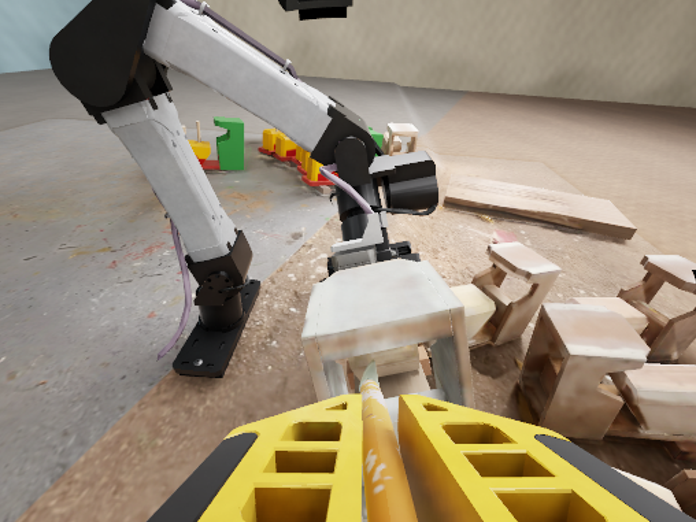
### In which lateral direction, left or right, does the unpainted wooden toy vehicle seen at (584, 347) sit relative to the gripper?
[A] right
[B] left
A

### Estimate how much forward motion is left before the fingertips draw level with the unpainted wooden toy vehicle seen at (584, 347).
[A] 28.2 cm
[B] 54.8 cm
A

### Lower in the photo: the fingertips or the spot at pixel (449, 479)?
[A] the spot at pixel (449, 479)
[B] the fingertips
A

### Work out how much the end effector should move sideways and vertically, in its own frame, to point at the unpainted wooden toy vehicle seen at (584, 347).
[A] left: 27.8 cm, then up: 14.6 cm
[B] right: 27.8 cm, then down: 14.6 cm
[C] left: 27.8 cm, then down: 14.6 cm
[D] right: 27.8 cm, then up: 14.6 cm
B

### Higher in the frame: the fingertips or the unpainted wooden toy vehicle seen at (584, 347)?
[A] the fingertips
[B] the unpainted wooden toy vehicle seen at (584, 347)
B

